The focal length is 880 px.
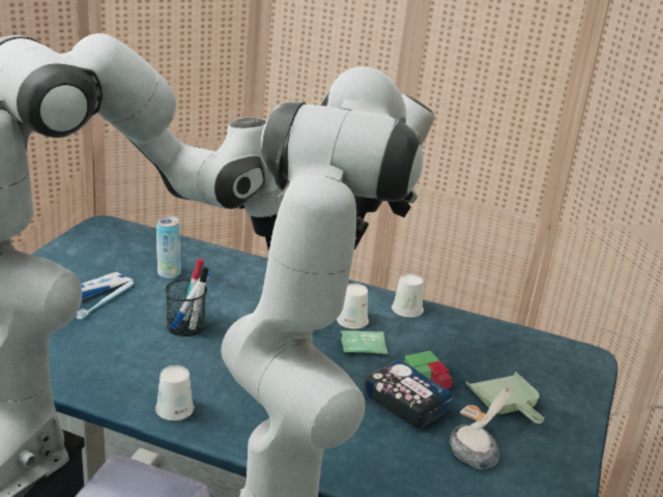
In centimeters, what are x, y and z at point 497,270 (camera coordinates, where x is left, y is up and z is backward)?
(-50.3, -6.7, -267.0)

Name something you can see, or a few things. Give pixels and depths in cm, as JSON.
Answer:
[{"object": "green tea bag packet", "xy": [376, 339], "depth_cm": 195.0}, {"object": "light blue drink can", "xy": [167, 244], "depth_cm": 206.2}, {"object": "black mesh pen holder", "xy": [180, 329], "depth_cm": 192.3}, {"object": "white paper cup", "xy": [169, 398], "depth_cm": 164.8}, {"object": "dark blue sanitary pad pack", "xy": [380, 385], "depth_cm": 173.5}, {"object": "white handled scrub brush", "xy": [476, 438], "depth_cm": 163.0}]

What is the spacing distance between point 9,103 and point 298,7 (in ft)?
4.924

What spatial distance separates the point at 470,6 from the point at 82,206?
1.293 meters

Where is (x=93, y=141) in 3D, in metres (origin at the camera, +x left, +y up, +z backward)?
(0.705, 0.318, -2.621)

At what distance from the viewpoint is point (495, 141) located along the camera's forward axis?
251.2 centimetres

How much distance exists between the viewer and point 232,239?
2992 mm

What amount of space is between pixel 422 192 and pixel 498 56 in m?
0.481

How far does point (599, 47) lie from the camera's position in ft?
7.412

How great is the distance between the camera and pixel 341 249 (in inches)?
44.00

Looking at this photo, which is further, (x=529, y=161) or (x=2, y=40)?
(x=529, y=161)

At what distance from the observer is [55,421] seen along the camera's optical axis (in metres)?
1.502

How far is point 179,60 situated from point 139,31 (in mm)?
149

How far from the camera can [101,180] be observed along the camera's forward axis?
2.687m

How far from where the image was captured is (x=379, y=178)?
1134 millimetres

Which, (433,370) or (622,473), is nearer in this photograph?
(433,370)

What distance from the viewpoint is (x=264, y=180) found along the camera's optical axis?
157.8cm

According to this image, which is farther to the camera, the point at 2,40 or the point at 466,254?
the point at 466,254
